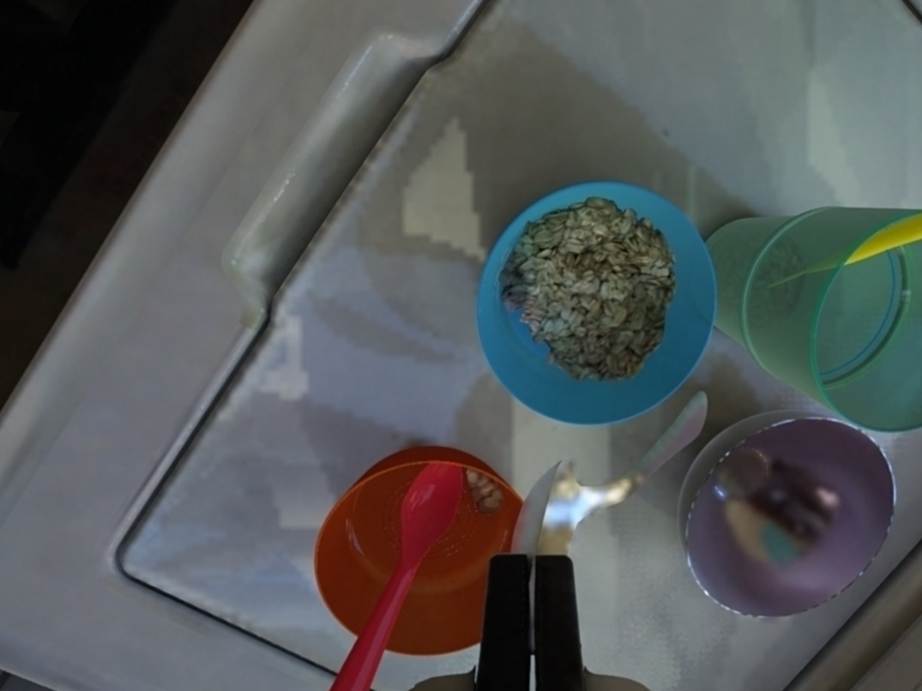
fingertips—the bowl near [780, 483] distance? (in cm) Format: JSON Answer: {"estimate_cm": 34.3}
fingertips—the oats near [651, 246] distance? (in cm) Format: JSON Answer: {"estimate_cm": 25.9}
fingertips—the yellow utensil near [911, 227] distance? (in cm) Format: JSON Answer: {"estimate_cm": 18.4}
